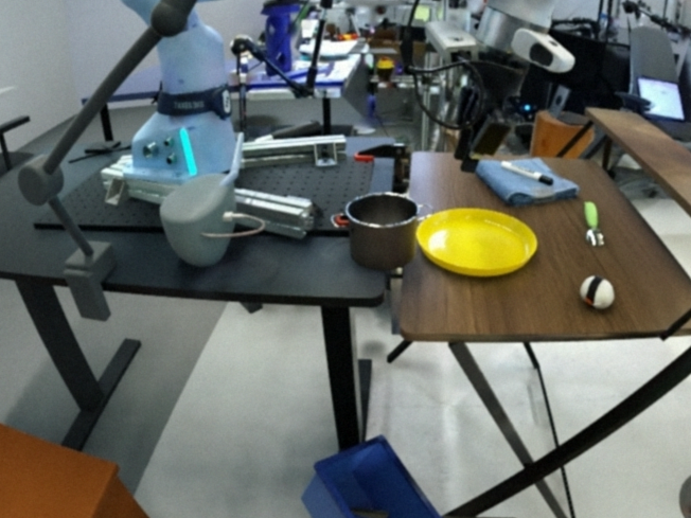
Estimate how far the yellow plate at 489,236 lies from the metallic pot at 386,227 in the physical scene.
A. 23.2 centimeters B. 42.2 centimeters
A
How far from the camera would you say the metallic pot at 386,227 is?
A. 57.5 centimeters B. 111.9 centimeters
A
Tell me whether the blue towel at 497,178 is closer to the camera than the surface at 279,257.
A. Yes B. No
B
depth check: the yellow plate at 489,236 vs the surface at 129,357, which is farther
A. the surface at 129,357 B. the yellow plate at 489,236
A
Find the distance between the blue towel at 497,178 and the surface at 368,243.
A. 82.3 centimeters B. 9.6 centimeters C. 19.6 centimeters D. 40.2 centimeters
D
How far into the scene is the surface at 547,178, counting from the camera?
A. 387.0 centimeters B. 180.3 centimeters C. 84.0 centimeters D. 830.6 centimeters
C
